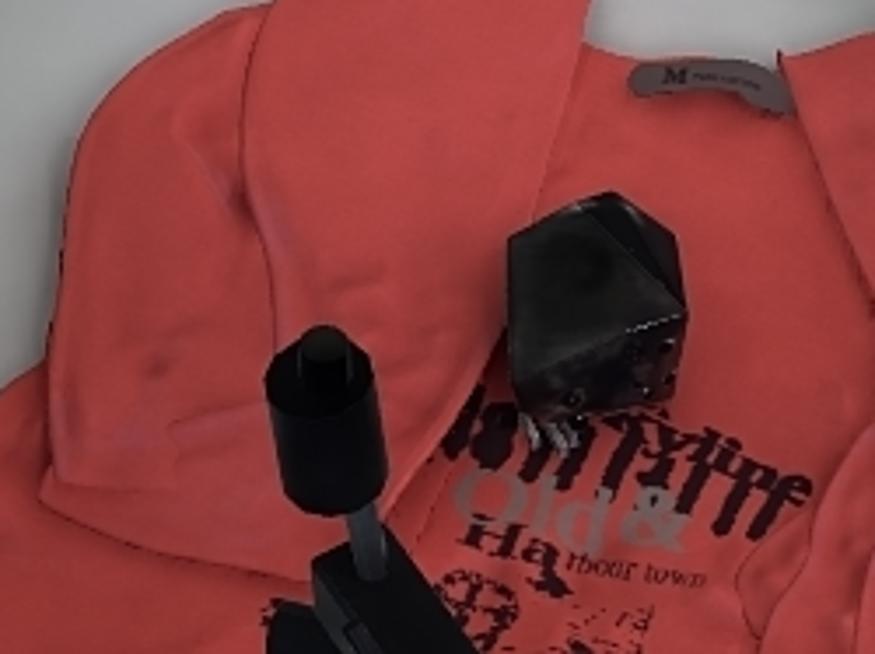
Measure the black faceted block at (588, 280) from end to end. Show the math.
Actual span: about 7.1 cm
Edges: (576, 203), (610, 415)
Apparent span = sqrt((610 - 576)^2 + (415 - 203)^2) = 215 px
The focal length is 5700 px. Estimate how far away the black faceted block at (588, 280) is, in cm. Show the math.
Depth = focal length * actual span / apparent span = 5700 * 7.1 / 215 = 188.2 cm
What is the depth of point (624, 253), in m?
1.876
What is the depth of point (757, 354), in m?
1.914
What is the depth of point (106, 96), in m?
1.965
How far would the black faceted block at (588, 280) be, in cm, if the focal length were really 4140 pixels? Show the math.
Depth = focal length * actual span / apparent span = 4140 * 7.1 / 215 = 136.7 cm
